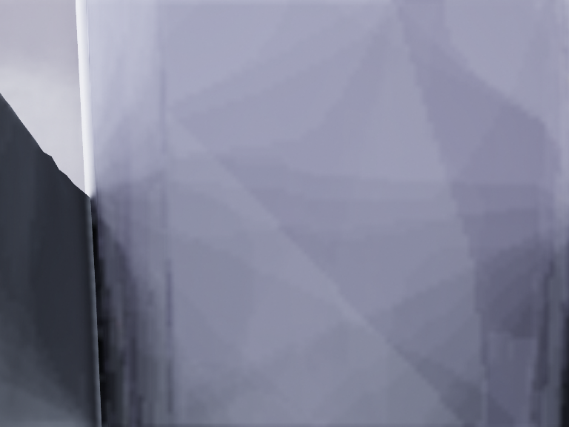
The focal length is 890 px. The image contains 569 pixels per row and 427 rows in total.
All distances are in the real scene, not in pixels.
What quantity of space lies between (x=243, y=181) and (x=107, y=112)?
0.011 metres

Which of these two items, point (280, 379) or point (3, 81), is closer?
point (280, 379)

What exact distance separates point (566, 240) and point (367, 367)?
1.7 cm

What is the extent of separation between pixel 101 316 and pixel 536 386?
32mm

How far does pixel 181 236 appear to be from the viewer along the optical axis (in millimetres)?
62

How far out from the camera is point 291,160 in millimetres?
61

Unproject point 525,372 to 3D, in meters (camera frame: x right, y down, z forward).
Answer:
(0.017, 0.011, 0.064)

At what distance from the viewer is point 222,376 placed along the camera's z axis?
0.064m

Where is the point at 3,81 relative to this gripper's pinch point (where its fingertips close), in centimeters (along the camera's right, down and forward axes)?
(-5.1, -2.3, 6.1)

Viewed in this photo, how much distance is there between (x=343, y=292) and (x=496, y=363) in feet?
0.040

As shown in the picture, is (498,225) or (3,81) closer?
(498,225)

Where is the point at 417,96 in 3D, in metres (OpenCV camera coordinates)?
(0.009, -0.008, 0.060)

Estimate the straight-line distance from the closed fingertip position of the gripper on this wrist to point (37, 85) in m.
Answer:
0.079

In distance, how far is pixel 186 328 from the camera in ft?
0.208

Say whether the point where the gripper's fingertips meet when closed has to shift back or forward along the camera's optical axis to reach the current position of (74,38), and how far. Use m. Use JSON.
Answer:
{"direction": "forward", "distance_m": 0.059}

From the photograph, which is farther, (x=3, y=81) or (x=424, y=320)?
(x=3, y=81)

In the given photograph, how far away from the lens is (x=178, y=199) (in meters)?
0.061

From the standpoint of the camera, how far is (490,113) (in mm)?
60

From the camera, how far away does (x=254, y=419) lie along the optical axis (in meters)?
0.065

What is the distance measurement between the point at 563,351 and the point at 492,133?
1.7 cm

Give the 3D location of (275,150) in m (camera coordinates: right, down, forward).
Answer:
(-0.001, -0.004, 0.061)

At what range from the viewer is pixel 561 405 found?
6.5 cm

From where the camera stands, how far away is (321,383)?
2.52 inches
